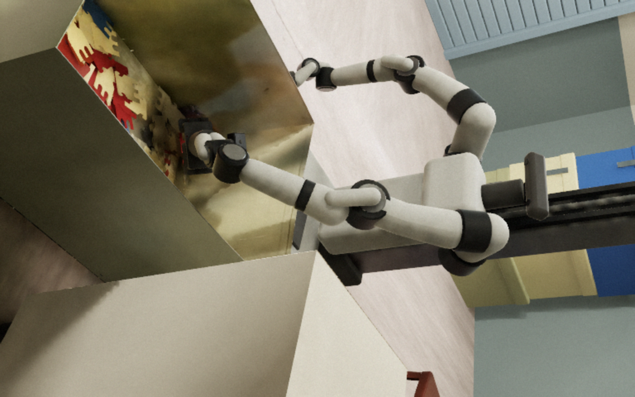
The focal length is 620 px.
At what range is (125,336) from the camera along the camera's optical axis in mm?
841

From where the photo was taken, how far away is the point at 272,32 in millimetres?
2079

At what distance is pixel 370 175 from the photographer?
105.43 inches

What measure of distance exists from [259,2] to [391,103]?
1219 millimetres

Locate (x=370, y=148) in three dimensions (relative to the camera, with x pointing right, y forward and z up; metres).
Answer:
(0.237, 2.739, 0.222)

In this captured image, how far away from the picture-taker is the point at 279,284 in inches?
30.40

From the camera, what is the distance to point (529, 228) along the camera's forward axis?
1436mm

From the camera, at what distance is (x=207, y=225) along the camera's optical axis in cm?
97.5

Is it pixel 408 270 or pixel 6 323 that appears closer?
pixel 6 323

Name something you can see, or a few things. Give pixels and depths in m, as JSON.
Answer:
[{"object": "blue plate", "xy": [99, 15], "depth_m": 1.262}, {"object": "cream plate", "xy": [105, 83], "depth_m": 1.248}]

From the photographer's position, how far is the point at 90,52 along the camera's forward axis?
1.206 meters

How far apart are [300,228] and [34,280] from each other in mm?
675

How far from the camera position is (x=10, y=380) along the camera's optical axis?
0.893m

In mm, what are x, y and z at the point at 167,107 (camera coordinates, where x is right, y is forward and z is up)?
(-349, 1435, 213)

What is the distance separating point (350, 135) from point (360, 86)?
31.7 centimetres

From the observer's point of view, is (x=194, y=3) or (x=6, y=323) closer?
(x=6, y=323)

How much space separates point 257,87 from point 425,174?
44.7 cm

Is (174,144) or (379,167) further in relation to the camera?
(379,167)
